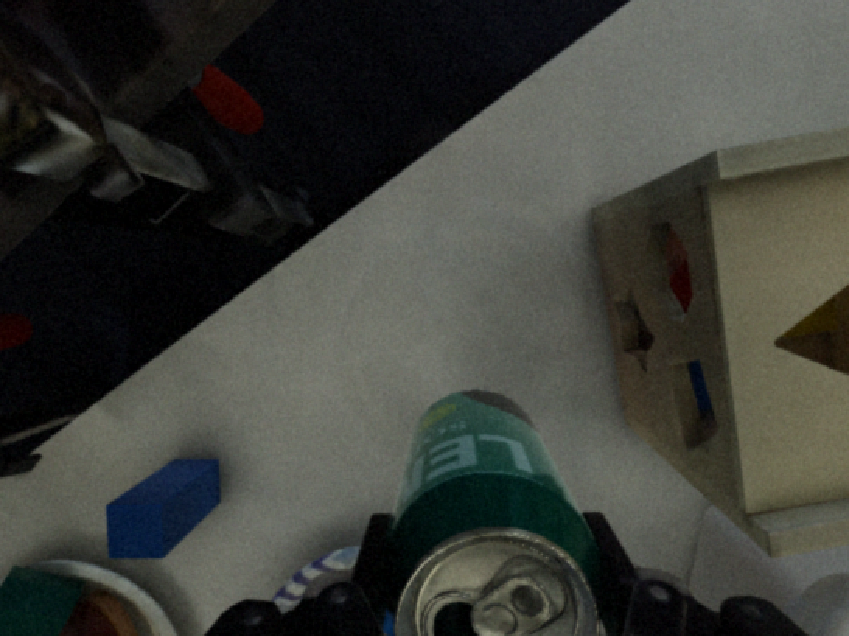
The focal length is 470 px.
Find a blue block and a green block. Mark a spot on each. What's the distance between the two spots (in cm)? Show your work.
Blue block: at (174, 495), depth ≈ 25.6 cm
Green block: at (14, 615), depth ≈ 26.4 cm
Gap across the image ≈ 11.9 cm
Depth gap = 26.4 - 25.6 = 0.8 cm
Distance = √(gap across the image² + depth gap²) = √(11.9² + 0.8²) = 11.9 cm
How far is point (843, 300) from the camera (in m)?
0.27
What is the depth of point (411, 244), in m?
0.29
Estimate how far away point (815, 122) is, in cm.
28.5
